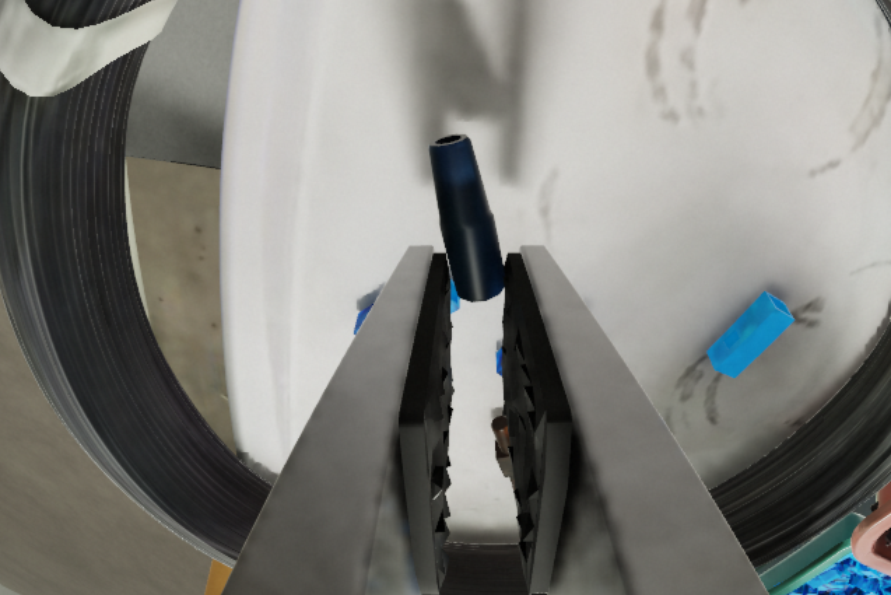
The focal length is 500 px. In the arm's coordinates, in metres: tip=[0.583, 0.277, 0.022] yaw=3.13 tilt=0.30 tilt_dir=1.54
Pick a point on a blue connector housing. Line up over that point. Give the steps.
Blue connector housing: at (751, 322)
Going straight down, the gripper lands at: (475, 210)
Offset right in the image ≈ 0.076 m
Offset up in the image ≈ -0.029 m
Image right, in the arm's axes = (cos(yaw), sin(yaw)) = (cos(3.13), sin(3.13)) = (-1.000, 0.012)
Image up, in the arm's axes = (-sin(yaw), cos(yaw)) = (-0.012, -1.000)
Move = offset right × image right + offset up × image up = 0.076 × (-1.000, 0.012) + (-0.029) × (-0.012, -1.000) = (-0.076, 0.030) m
Goal = tip + move = (0.583, 0.277) + (-0.076, 0.030) = (0.507, 0.307) m
Length of the move = √((-0.076)² + 0.030²) = 0.082 m
Lined up already (within 0.02 m)? 0.082 ≥ 0.02, so no
